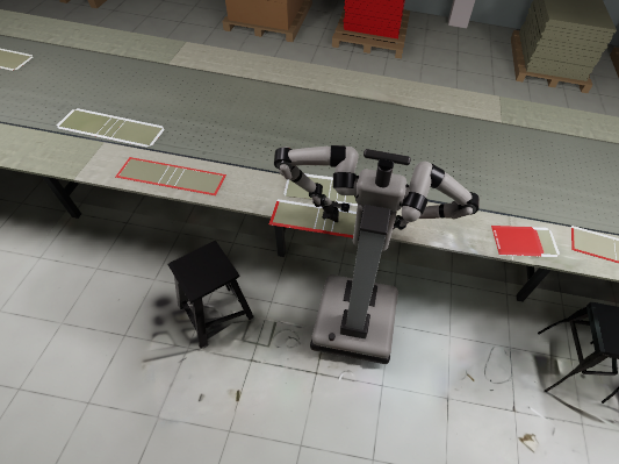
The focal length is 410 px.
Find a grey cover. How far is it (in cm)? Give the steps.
Position in the image: (81, 122)
Opposite edges: (64, 117), (157, 137)
Span in the image = √((157 - 64)² + (137 - 117)²) = 95 px
Physical span ≈ 58.5 cm
Depth = focal length × physical span / span in the image = 410 × 58.5 / 95 = 252.5 cm
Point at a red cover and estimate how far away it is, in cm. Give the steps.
Position in the image: (524, 244)
Opposite edges: (494, 240), (555, 242)
Span in the image = √((555 - 494)² + (242 - 240)²) = 61 px
Physical span ≈ 33.2 cm
Depth = focal length × physical span / span in the image = 410 × 33.2 / 61 = 223.1 cm
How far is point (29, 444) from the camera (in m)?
2.123
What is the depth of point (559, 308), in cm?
288.3
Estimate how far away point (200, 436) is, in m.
2.214
